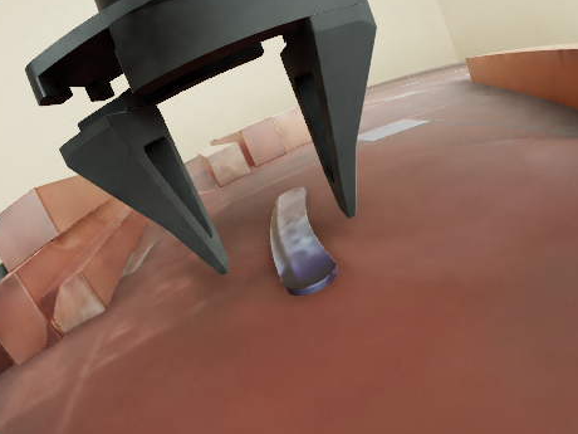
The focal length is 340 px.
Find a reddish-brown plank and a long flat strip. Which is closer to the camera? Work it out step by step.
Reddish-brown plank: at (93, 289), depth: about 17.4 cm
Long flat strip: at (298, 248), depth: about 14.4 cm
Depths: 14.4 < 17.4
Closer: long flat strip
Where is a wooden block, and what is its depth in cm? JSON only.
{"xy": [215, 157], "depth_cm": 38.0}
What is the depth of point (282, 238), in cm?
16.1
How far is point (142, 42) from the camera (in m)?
0.07
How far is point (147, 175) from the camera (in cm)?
8.8
